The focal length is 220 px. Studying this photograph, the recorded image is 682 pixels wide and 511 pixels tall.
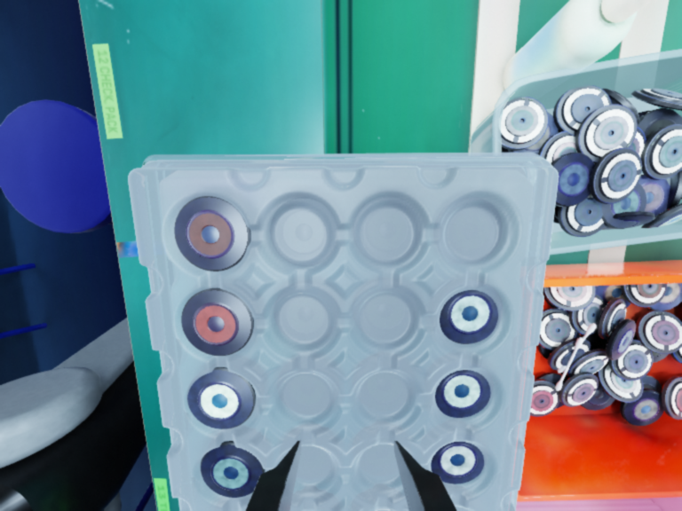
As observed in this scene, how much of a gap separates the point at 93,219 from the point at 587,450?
1.013 metres

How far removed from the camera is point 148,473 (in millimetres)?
1218

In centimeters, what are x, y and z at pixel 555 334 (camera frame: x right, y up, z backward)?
(25.1, -9.2, -26.3)

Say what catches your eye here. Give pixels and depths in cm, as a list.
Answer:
- tray (361, 368): 16.3 cm
- speaker (476, 310): 16.4 cm

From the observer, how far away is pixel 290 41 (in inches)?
9.62

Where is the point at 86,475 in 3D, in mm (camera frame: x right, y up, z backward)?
(-346, -300, -305)

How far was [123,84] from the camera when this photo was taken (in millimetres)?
252

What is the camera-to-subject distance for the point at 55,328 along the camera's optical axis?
3.628ft

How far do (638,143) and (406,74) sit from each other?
236 mm

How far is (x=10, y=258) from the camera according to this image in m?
1.059

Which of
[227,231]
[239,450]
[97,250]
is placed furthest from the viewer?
[97,250]

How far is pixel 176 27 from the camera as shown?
0.243m

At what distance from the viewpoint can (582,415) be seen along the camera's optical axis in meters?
0.298

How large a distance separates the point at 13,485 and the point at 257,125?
0.494 m

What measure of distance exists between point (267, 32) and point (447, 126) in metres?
0.222

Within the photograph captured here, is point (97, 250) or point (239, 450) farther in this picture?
point (97, 250)

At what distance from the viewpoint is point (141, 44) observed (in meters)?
0.246

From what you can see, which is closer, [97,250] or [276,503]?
[276,503]
